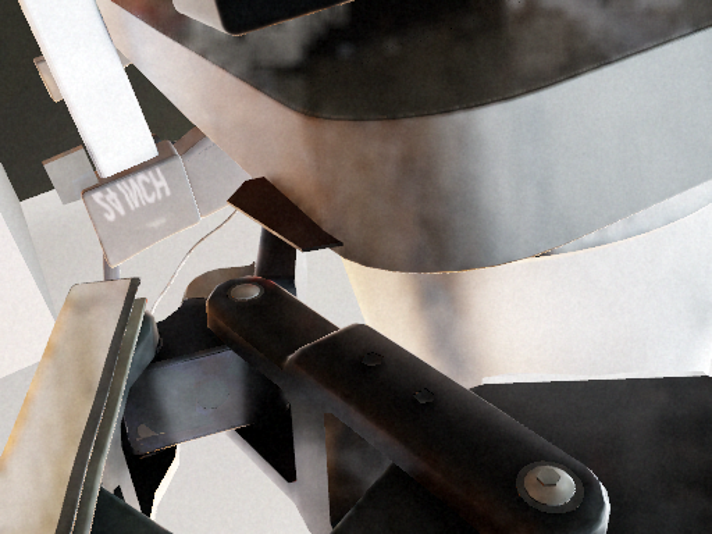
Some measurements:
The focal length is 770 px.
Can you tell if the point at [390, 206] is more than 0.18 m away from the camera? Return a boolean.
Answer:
False
